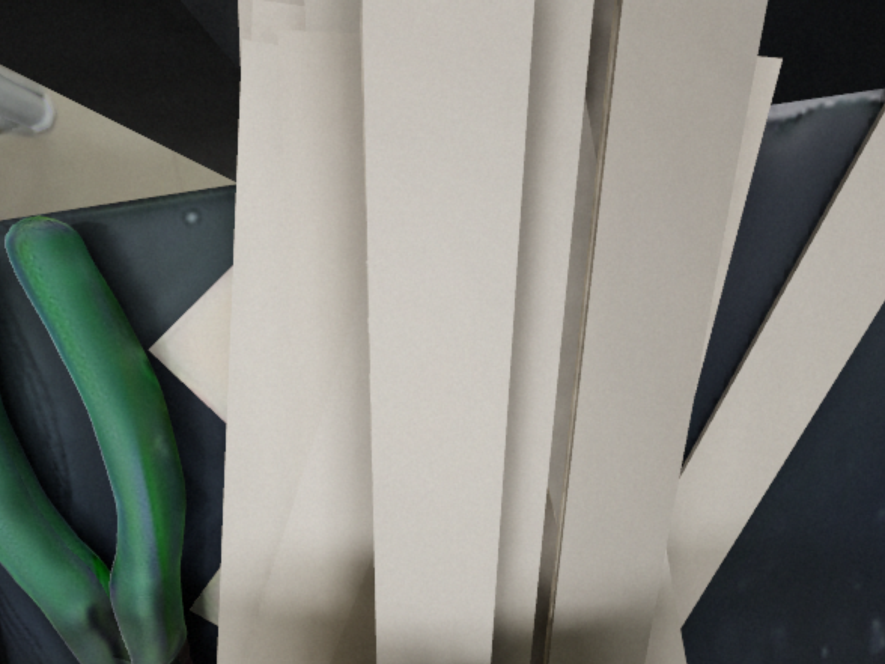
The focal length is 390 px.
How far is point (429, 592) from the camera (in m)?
0.084
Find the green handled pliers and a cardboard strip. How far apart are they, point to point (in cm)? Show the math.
Green handled pliers: at (113, 374), depth ≈ 9.3 cm
Cardboard strip: at (646, 356), depth ≈ 8.6 cm
Gap in the image plane ≈ 12.4 cm
Depth gap = 9.3 - 8.6 = 0.7 cm
Total distance = √(gap in the image plane² + depth gap²) = √(12.4² + 0.7²) = 12.4 cm
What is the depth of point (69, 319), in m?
0.089
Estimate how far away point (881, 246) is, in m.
0.098
